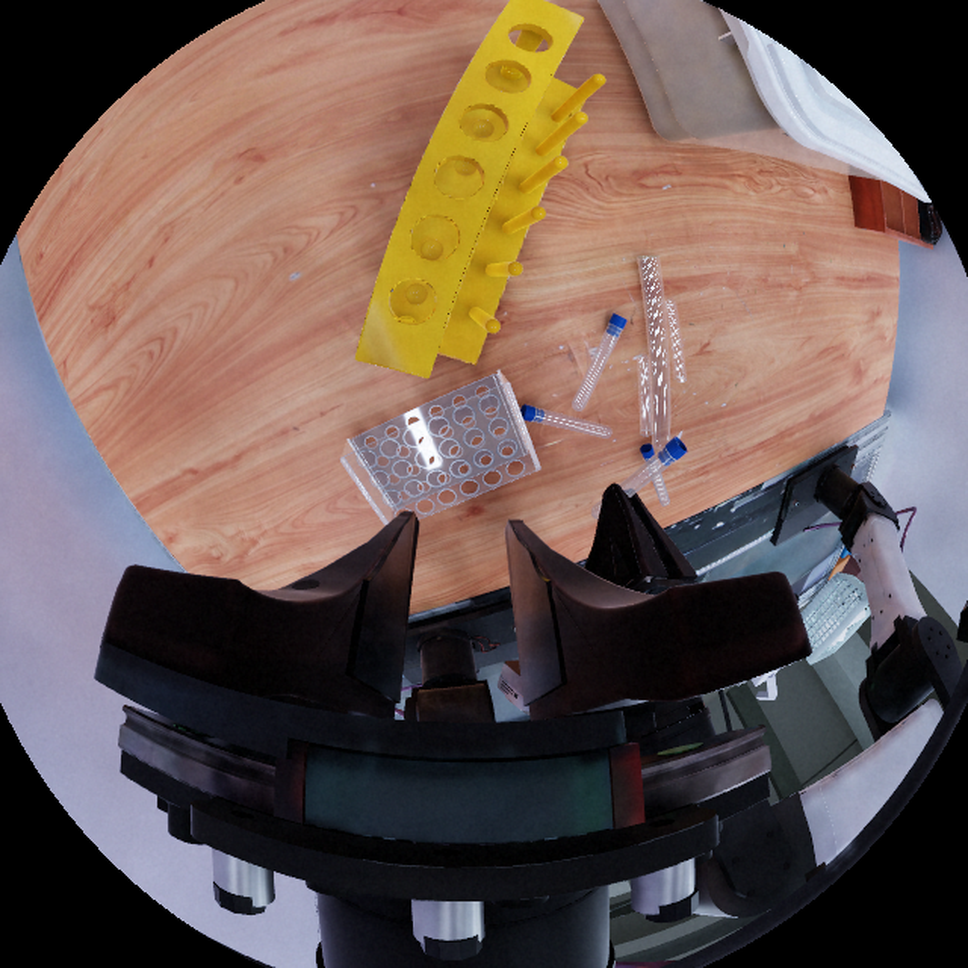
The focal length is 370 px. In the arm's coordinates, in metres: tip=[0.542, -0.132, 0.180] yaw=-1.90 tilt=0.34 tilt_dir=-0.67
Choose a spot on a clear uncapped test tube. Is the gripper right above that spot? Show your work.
Clear uncapped test tube: at (646, 392)
Where the gripper would land: (440, 390)
Error right in the image ≈ 0.171 m
Error up in the image ≈ 0.003 m
Image right, in the arm's axes = (cos(yaw), sin(yaw)) = (cos(-1.90), sin(-1.90)) = (-0.323, -0.946)
Image up, in the arm's axes = (-sin(yaw), cos(yaw)) = (0.946, -0.323)
Move = error right * image right + error up * image up = 0.171 * (-0.323, -0.946) + 0.003 * (0.946, -0.323) = (-0.052, -0.163) m
Target = tip + move = (0.542, -0.132) + (-0.052, -0.163) = (0.490, -0.295) m
Distance to move = sqrt((-0.052)^2 + (-0.163)^2) = 0.171 m
Lined up (within 0.02 m)? 0.171 >= 0.02, so no
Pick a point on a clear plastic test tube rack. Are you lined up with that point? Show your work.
Clear plastic test tube rack: at (356, 462)
Where the gripper would land: (440, 390)
Error right in the image ≈ -0.064 m
Error up in the image ≈ -0.038 m
Image right, in the arm's axes = (cos(yaw), sin(yaw)) = (cos(-1.90), sin(-1.90)) = (-0.323, -0.946)
Image up, in the arm's axes = (-sin(yaw), cos(yaw)) = (0.946, -0.323)
Move = error right * image right + error up * image up = -0.064 * (-0.323, -0.946) + (-0.038) * (0.946, -0.323) = (-0.015, 0.073) m
Target = tip + move = (0.542, -0.132) + (-0.015, 0.073) = (0.527, -0.059) m
Distance to move = sqrt((-0.015)^2 + 0.073^2) = 0.075 m
Lined up (within 0.02 m)? 0.075 >= 0.02, so no
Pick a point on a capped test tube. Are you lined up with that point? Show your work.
Capped test tube: at (654, 466)
Where the gripper would land: (440, 390)
Error right in the image ≈ 0.126 m
Error up in the image ≈ -0.017 m
Image right, in the arm's axes = (cos(yaw), sin(yaw)) = (cos(-1.90), sin(-1.90)) = (-0.323, -0.946)
Image up, in the arm's axes = (-sin(yaw), cos(yaw)) = (0.946, -0.323)
Move = error right * image right + error up * image up = 0.126 * (-0.323, -0.946) + (-0.017) * (0.946, -0.323) = (-0.057, -0.114) m
Target = tip + move = (0.542, -0.132) + (-0.057, -0.114) = (0.485, -0.246) m
Distance to move = sqrt((-0.057)^2 + (-0.114)^2) = 0.127 m
Lined up (within 0.02 m)? 0.127 >= 0.02, so no
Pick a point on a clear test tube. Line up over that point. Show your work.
Clear test tube: at (540, 418)
Where the gripper would land: (440, 390)
Error right in the image ≈ 0.077 m
Error up in the image ≈ -0.020 m
Image right, in the arm's axes = (cos(yaw), sin(yaw)) = (cos(-1.90), sin(-1.90)) = (-0.323, -0.946)
Image up, in the arm's axes = (-sin(yaw), cos(yaw)) = (0.946, -0.323)
Move = error right * image right + error up * image up = 0.077 * (-0.323, -0.946) + (-0.020) * (0.946, -0.323) = (-0.044, -0.066) m
Target = tip + move = (0.542, -0.132) + (-0.044, -0.066) = (0.498, -0.198) m
Distance to move = sqrt((-0.044)^2 + (-0.066)^2) = 0.079 m
Lined up before the move (within 0.02 m)? 0.079 >= 0.02, so no
